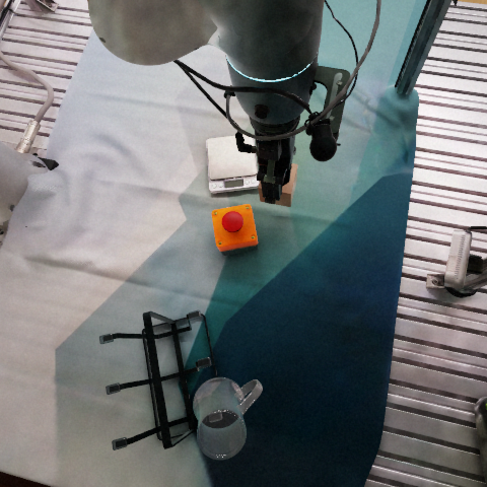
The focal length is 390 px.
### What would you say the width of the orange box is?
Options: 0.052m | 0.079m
0.079m

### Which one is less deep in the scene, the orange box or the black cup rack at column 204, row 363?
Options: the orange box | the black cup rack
the black cup rack

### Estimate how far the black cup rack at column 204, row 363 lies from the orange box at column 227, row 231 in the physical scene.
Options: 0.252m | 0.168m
0.252m

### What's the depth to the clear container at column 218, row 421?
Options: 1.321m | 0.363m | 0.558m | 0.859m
0.558m

